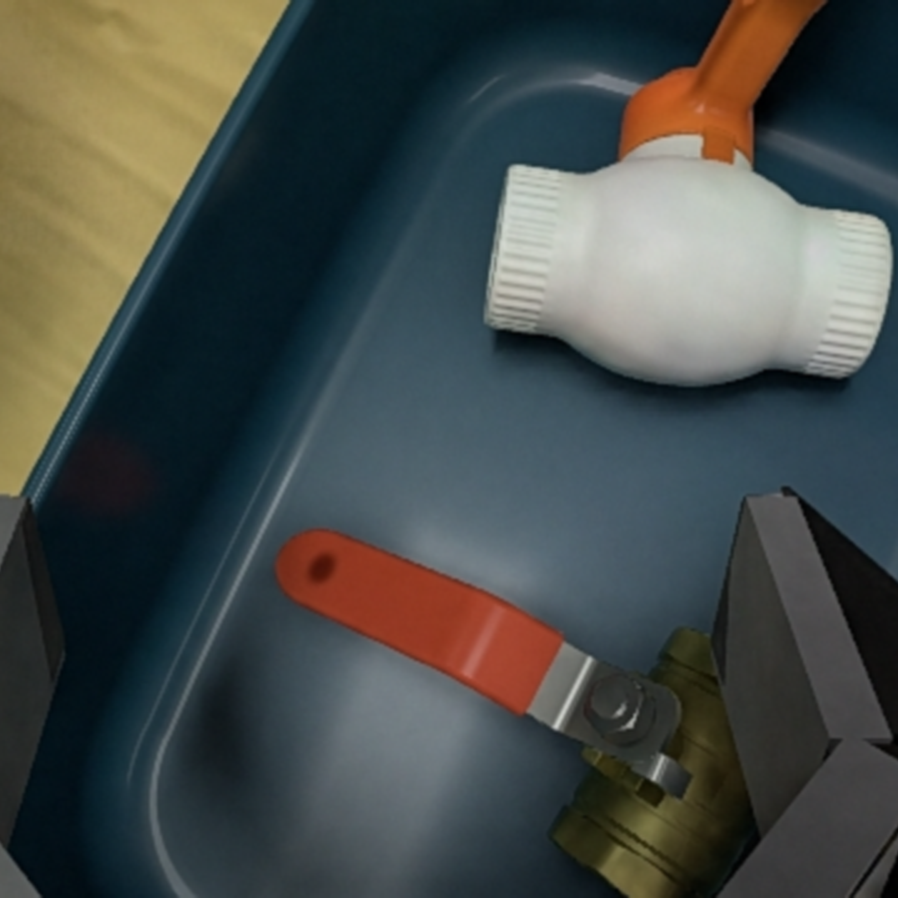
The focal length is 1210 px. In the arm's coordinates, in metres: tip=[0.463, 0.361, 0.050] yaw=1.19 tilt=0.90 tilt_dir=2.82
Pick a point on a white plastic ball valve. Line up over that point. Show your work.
White plastic ball valve: at (739, 263)
Where the gripper would land: (419, 574)
Gap right in the image ≈ 0.059 m
Gap up in the image ≈ 0.053 m
Image right, in the arm's axes = (cos(yaw), sin(yaw)) = (cos(1.19), sin(1.19)) = (0.372, 0.928)
Image up, in the arm's axes = (-sin(yaw), cos(yaw)) = (-0.928, 0.372)
Move = gap right × image right + gap up × image up = 0.059 × (0.372, 0.928) + 0.053 × (-0.928, 0.372) = (-0.027, 0.074) m
New position = tip + move = (0.463, 0.361) + (-0.027, 0.074) = (0.436, 0.435) m
Length of the move = √((-0.027)² + 0.074²) = 0.079 m
Lined up already (within 0.02 m)? 0.079 ≥ 0.02, so no
